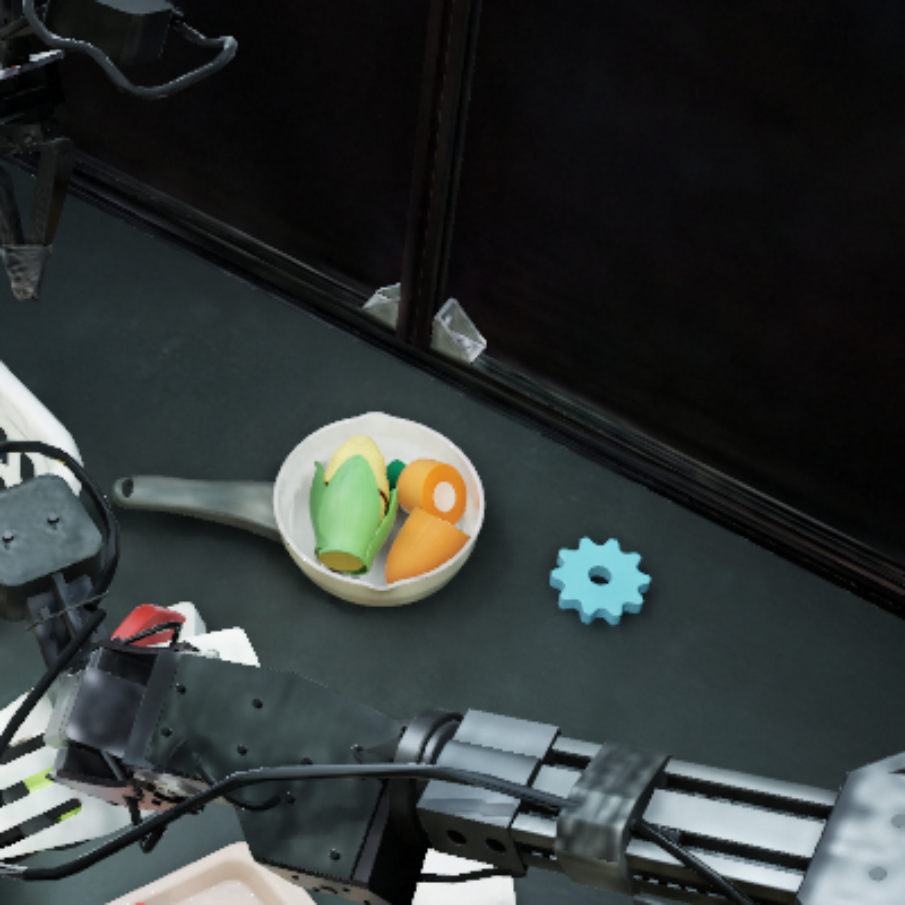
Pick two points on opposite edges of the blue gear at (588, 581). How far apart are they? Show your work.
Physical span ≈ 5.4 cm
Endpoints: (550, 581), (649, 581)
Span in pixels = 649 - 550 = 99 px
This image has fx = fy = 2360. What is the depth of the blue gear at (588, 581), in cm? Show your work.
Depth = focal length · physical span / span in pixels = 2360 · 5.4 / 99 = 128.7 cm
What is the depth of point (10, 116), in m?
1.141
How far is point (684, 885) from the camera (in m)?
0.730
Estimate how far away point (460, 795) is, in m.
0.764
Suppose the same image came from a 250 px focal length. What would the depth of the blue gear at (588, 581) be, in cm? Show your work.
Depth = focal length · physical span / span in pixels = 250 · 5.4 / 99 = 13.6 cm
